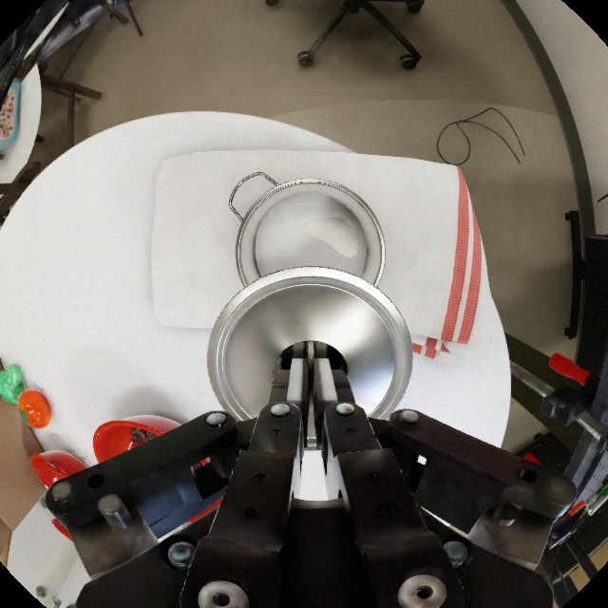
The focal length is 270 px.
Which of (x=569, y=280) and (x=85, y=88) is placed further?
(x=569, y=280)

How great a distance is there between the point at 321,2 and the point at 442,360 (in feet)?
4.691

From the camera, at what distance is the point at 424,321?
20.8 centimetres

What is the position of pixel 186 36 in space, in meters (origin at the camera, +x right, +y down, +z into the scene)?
(-0.505, -1.152, 0.699)

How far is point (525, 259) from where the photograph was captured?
3.091 ft

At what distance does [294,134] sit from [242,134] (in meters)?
0.043

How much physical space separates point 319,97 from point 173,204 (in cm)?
91.9

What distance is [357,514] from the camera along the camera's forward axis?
3.7cm

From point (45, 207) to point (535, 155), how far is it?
5.310 feet

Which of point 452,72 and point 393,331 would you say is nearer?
point 393,331

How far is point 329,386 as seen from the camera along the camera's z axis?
0.306 ft

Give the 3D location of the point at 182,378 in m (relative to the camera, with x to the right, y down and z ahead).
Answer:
(-0.119, 0.074, 0.246)

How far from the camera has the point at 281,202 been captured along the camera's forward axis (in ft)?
0.647

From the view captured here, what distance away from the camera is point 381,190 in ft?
0.627

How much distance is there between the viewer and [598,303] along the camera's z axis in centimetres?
46.7

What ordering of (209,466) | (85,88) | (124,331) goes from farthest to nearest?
(85,88)
(124,331)
(209,466)

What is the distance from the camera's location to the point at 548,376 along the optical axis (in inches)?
12.42
